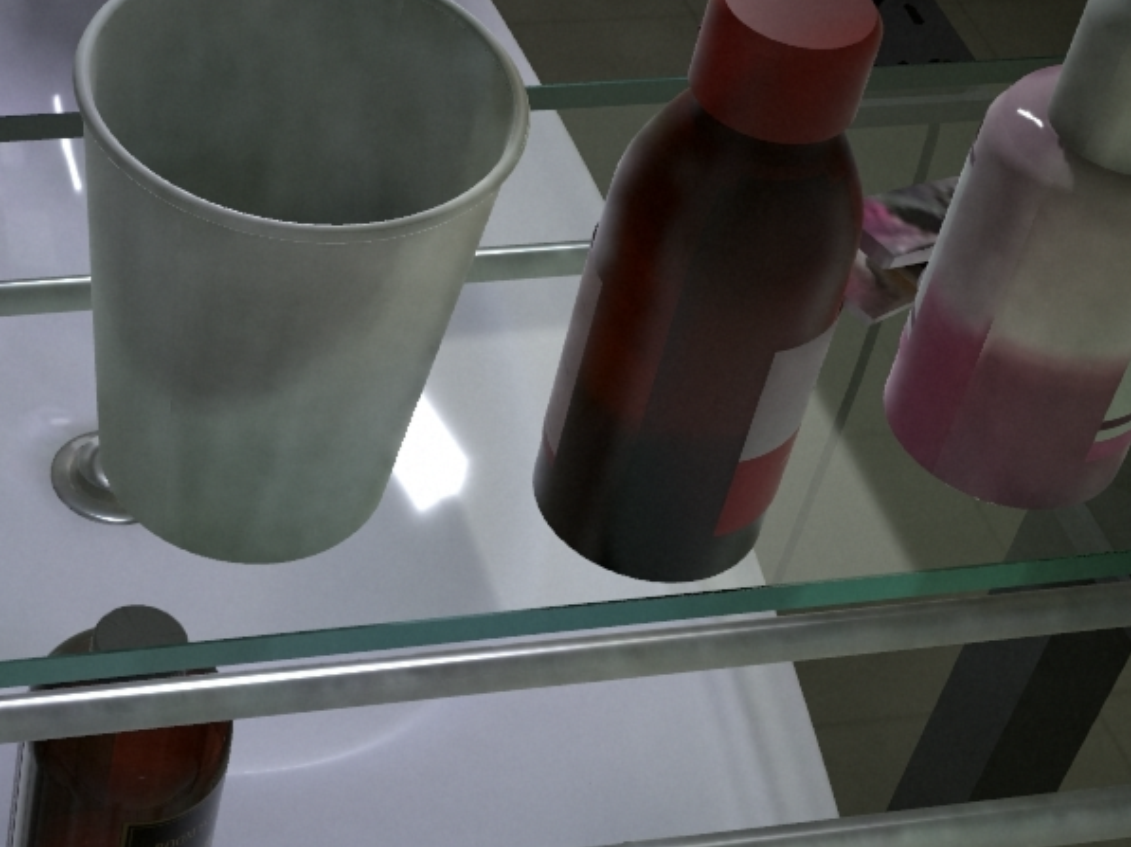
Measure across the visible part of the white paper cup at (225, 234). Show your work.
Real size ≈ 5.9 cm
Opposite edges: (85, 177), (447, 325)
Apparent size = sqrt((447 - 85)^2 + (325 - 177)^2) = 391 px
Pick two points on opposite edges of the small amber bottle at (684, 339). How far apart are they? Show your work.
Real size ≈ 3.9 cm
Opposite edges: (574, 308), (818, 377)
Apparent size = sqrt((818 - 574)^2 + (377 - 308)^2) = 254 px
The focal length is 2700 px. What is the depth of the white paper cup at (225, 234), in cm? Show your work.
Distance from the camera = focal length * real size / apparent size = 2700 * 5.9 / 391 = 40.7 cm
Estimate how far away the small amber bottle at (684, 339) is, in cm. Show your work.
Distance from the camera = focal length * real size / apparent size = 2700 * 3.9 / 254 = 41.5 cm
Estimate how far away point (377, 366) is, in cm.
40.7
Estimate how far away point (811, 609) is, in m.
2.183
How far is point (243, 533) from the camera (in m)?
0.433
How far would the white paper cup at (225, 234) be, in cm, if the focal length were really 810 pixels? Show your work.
Distance from the camera = focal length * real size / apparent size = 810 * 5.9 / 391 = 12.2 cm
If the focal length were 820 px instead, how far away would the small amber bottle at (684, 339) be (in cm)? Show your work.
Distance from the camera = focal length * real size / apparent size = 820 * 3.9 / 254 = 12.6 cm
